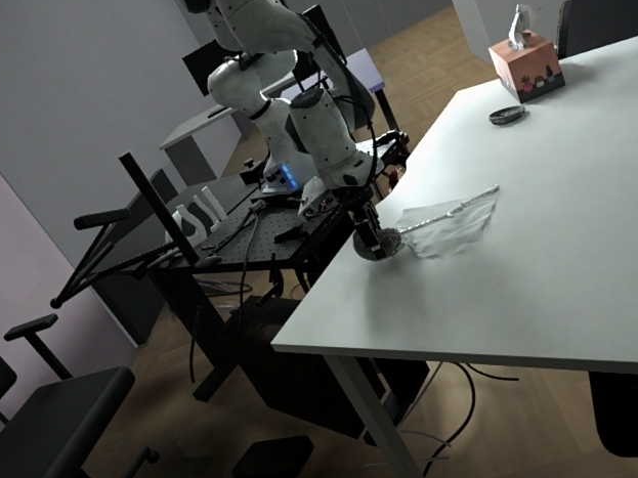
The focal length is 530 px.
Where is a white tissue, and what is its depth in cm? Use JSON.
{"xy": [515, 34], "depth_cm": 141.2}
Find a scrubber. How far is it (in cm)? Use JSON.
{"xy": [389, 240], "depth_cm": 106.8}
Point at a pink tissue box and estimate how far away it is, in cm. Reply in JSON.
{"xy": [513, 61], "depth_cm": 139.4}
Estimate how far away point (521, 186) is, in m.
1.08
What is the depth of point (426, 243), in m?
1.07
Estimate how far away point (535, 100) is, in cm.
141.8
